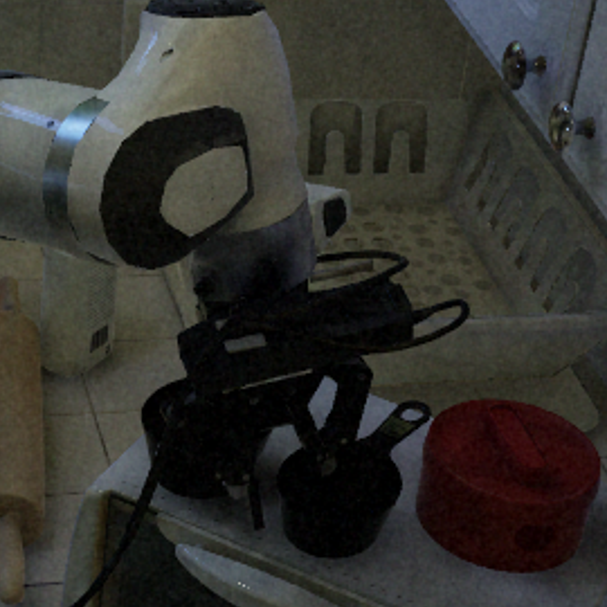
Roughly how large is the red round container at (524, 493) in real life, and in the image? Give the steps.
Real size ≈ 11.5 cm
Opposite edges: (423, 464), (591, 506)
Size in pixels = √((591 − 423)² + (506 − 464)²) = 173 px
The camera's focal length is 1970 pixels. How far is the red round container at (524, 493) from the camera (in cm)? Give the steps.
Depth = focal length × real size ÷ size in pixels = 1970 × 11.5 ÷ 173 = 131.0 cm
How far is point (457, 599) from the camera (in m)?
1.296
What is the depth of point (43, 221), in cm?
110.8
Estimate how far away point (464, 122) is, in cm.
210.0
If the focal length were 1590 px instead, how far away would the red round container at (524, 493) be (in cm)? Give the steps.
Depth = focal length × real size ÷ size in pixels = 1590 × 11.5 ÷ 173 = 105.7 cm
